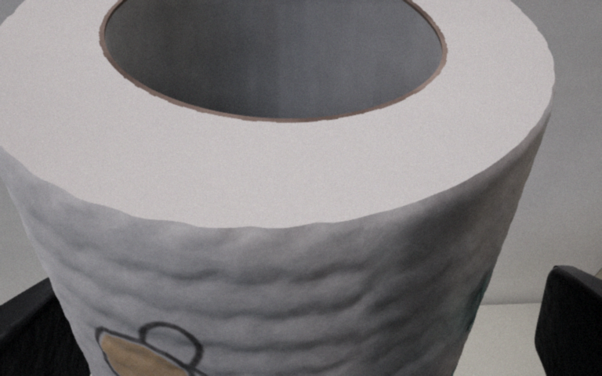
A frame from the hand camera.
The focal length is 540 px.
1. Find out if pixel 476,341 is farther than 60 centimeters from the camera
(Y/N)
Y
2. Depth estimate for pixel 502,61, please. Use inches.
Around 3.0 inches.
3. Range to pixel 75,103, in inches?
Roughly 2.4 inches.
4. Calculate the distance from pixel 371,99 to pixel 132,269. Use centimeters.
It's about 6.7 centimeters.
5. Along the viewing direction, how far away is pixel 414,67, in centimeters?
9.3 centimeters from the camera.
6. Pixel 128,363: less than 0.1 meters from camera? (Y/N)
Y
